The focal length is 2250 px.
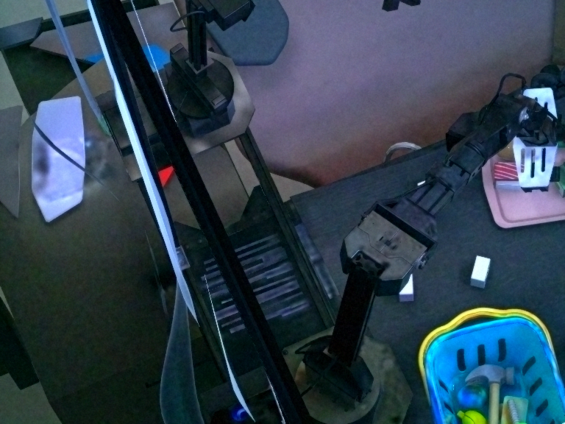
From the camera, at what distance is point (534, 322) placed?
127.60 inches

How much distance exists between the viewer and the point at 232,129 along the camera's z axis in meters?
3.471

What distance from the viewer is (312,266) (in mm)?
3399

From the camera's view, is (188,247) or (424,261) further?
(188,247)

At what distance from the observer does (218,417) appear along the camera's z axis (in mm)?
3260

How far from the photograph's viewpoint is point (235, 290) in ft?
6.758

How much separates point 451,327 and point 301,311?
264 mm

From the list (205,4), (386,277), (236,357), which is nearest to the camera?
(386,277)

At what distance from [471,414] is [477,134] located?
1.502 ft

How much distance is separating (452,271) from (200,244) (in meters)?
0.386

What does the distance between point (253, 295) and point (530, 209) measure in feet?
4.690

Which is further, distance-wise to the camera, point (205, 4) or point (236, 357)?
point (236, 357)

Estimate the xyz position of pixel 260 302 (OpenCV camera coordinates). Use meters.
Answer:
(-0.033, 0.138, 3.404)

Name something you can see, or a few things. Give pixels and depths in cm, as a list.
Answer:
- hammer (489, 376): 331.1 cm
- shiny round toy (477, 396): 329.4 cm

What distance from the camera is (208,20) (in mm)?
3166

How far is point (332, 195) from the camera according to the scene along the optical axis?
135.99 inches

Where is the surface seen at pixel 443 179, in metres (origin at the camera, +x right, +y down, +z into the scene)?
(0.217, -0.043, 3.022)

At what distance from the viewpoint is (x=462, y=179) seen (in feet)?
9.955
